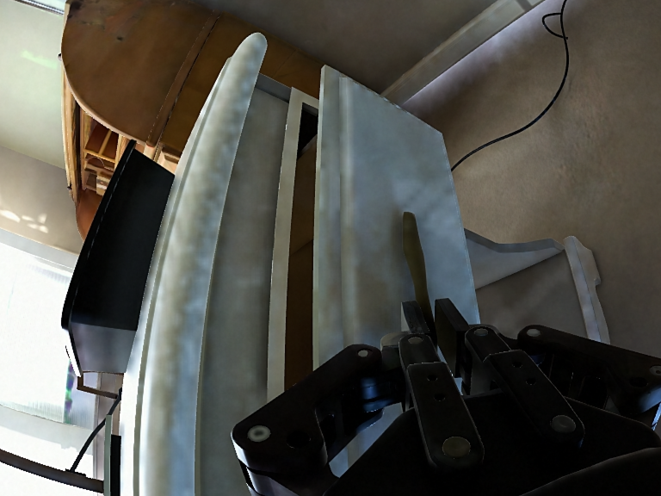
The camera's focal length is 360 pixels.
Of point [18, 36] and the black box at [101, 310], the shallower in depth is the black box at [101, 310].
Of point [46, 11] and point [132, 223], the camera is farther from point [46, 11].
The estimated depth of point [283, 490] from the camera is 7.2 cm.
Of point [182, 460] and point [276, 189], the one sitting further away is point [276, 189].
Point [283, 490] and point [276, 189] sit about 19.6 cm from each other.
